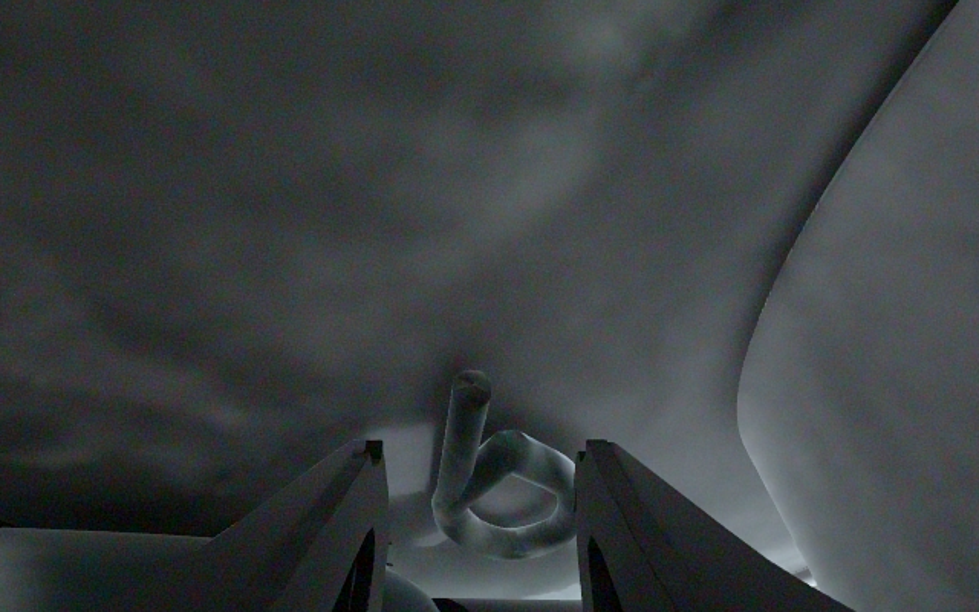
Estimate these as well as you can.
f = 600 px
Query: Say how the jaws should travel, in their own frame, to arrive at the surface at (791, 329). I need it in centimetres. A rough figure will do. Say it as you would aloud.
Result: right five centimetres, then up two centimetres, then forward one centimetre
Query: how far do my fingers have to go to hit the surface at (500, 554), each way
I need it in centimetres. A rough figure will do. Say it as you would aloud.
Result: right zero centimetres, then down five centimetres, then forward three centimetres
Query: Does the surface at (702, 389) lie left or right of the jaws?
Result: right
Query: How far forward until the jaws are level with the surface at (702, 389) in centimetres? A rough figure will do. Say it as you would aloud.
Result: three centimetres
